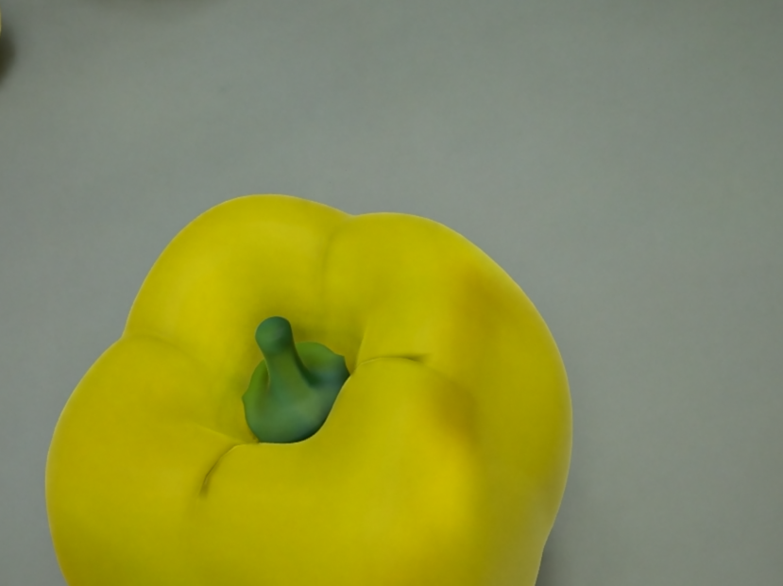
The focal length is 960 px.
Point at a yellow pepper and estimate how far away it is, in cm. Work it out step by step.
Pixel: (312, 393)
Edges: (54, 433), (572, 433)
Span in the image = 572 - 54 = 518 px
Physical span ~ 6.9 cm
Distance = focal length * physical span / span in the image = 960 * 6.9 / 518 = 12.8 cm
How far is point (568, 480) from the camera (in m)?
0.193
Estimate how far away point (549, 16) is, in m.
0.274
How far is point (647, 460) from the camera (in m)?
0.192
